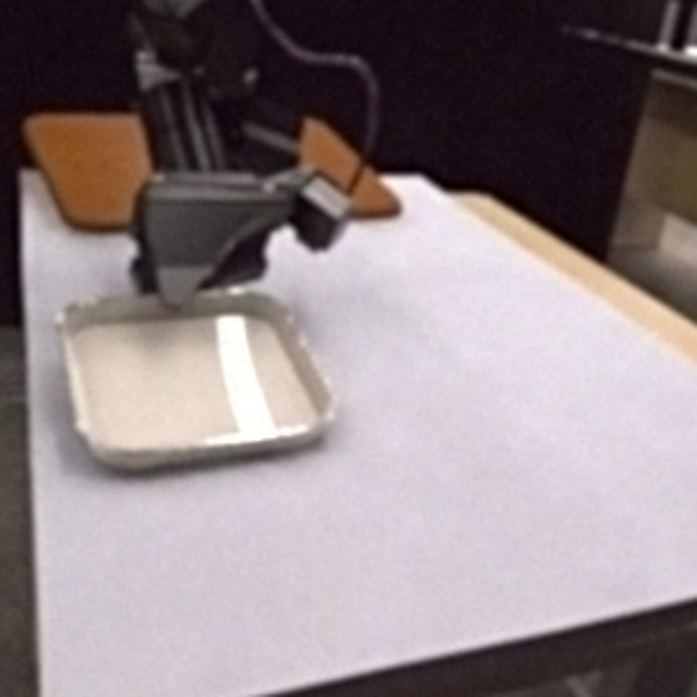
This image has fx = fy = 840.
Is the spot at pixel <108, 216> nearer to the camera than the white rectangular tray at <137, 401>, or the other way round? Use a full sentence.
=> In the comparison between the white rectangular tray at <137, 401> and the spot at pixel <108, 216>, the closer to the camera is the white rectangular tray at <137, 401>.
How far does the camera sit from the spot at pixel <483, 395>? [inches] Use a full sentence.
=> Measured from the camera, the spot at pixel <483, 395> is 23.0 inches away.
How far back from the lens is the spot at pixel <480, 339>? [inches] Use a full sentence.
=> From where the picture was taken, the spot at pixel <480, 339> is about 26.5 inches away.
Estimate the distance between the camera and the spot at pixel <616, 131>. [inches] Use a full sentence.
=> The camera sees the spot at pixel <616, 131> at a depth of 75.6 inches.
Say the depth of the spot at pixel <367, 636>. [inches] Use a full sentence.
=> The camera sees the spot at pixel <367, 636> at a depth of 14.4 inches.
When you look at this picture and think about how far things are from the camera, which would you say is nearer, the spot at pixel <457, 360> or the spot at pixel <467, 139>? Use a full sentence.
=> Of the spot at pixel <467, 139> and the spot at pixel <457, 360>, the one nearer the lens is the spot at pixel <457, 360>.
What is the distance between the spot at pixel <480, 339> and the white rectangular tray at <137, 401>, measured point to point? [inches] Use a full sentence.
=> The 3D distance between the spot at pixel <480, 339> and the white rectangular tray at <137, 401> comes to 11.3 inches.
